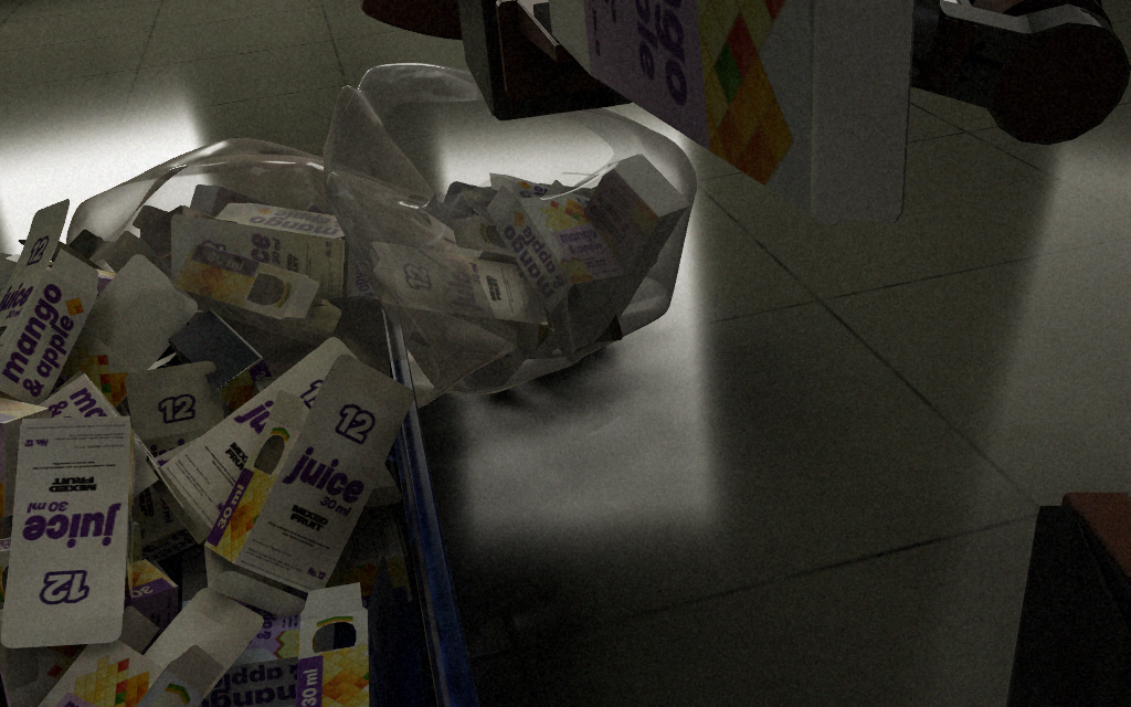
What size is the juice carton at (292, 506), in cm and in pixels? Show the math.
Real span: about 16.8 cm
Opposite edges: (246, 603), (363, 363)
Span in pixels = sqrt((363 - 246)^2 + (603 - 363)^2) = 267 px
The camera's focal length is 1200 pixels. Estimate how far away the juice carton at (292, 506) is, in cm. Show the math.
Depth = focal length * real span / span in pixels = 1200 * 16.8 / 267 = 75.5 cm
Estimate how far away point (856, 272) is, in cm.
127.7
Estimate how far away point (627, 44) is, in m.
0.214
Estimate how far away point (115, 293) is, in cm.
92.1
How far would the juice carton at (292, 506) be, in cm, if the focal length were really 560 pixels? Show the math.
Depth = focal length * real span / span in pixels = 560 * 16.8 / 267 = 35.2 cm
